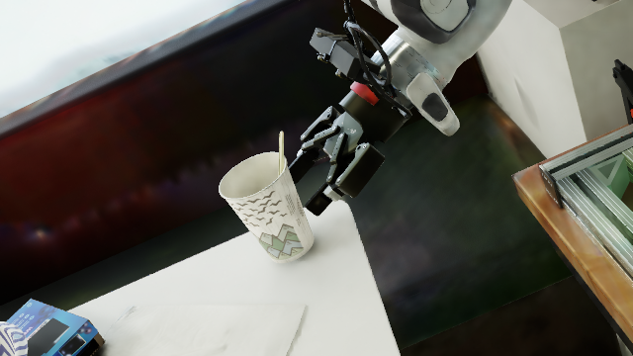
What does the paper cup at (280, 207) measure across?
approximately 2.9 in
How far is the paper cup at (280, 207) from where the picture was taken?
approximately 33.3 in
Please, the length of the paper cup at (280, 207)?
approximately 5.3 in
